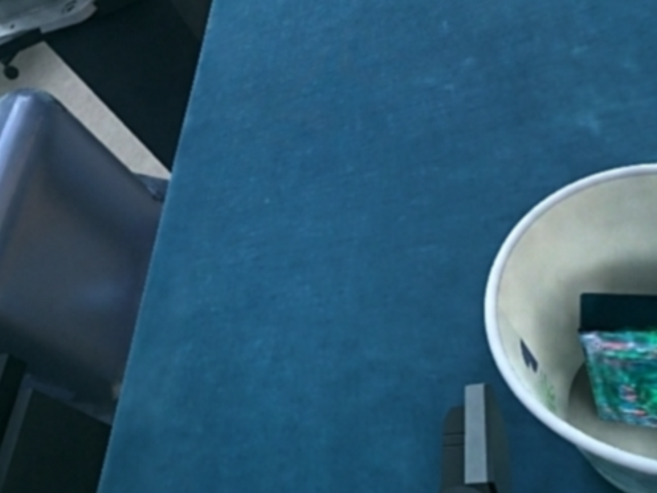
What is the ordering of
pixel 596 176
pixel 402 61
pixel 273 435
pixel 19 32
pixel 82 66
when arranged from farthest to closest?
pixel 82 66 > pixel 19 32 > pixel 402 61 > pixel 273 435 > pixel 596 176

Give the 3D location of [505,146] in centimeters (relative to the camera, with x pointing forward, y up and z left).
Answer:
(27.8, 4.4, -7.7)

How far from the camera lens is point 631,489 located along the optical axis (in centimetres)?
18.1

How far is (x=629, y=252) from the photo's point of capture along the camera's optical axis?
0.18m

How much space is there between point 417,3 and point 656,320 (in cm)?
24.8

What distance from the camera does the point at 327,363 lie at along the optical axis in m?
0.26

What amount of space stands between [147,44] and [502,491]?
0.53m

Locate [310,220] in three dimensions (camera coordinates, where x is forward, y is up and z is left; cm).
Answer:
(30.0, 1.3, 0.9)

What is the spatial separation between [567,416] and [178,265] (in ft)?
0.65

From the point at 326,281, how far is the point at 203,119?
6.23 inches

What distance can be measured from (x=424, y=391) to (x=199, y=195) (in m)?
0.17

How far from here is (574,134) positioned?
26.8 cm

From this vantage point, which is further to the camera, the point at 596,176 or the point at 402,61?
the point at 402,61

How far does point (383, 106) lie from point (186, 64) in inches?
13.13

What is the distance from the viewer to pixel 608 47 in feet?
0.93

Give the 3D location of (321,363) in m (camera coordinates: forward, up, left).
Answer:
(0.258, -0.048, 0.004)

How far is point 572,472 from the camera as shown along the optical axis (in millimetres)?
204

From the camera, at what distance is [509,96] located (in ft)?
0.96

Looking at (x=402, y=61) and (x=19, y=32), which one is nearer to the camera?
(x=402, y=61)

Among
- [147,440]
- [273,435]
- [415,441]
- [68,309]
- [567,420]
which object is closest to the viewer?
[567,420]

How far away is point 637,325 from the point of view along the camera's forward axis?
16.6cm

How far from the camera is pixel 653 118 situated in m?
0.26
